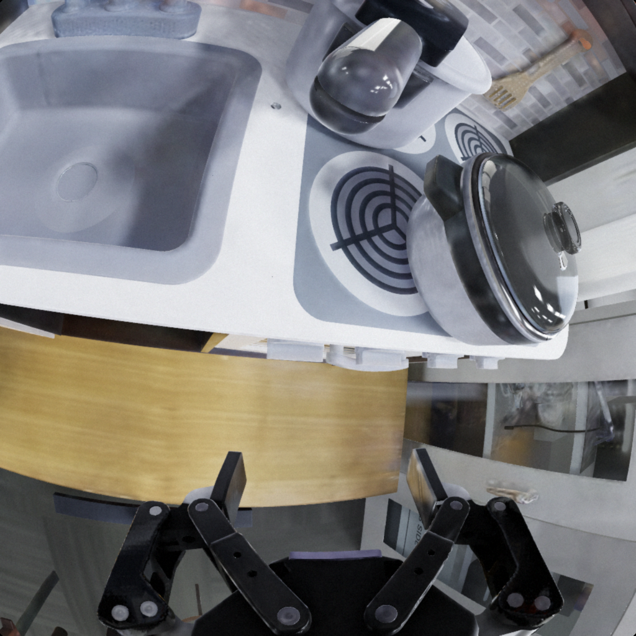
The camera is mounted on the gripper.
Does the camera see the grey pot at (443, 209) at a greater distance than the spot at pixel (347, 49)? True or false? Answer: True.
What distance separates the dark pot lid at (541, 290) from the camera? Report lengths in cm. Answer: ~12.5cm.
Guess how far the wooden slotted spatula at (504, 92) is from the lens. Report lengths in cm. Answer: ~22.7cm.
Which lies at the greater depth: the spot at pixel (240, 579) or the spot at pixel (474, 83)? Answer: The spot at pixel (474, 83).
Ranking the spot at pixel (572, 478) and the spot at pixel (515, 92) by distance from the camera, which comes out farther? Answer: The spot at pixel (572, 478).
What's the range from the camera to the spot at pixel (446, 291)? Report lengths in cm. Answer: ~15.8cm.
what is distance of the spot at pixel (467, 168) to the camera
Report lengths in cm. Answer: ~14.0cm.
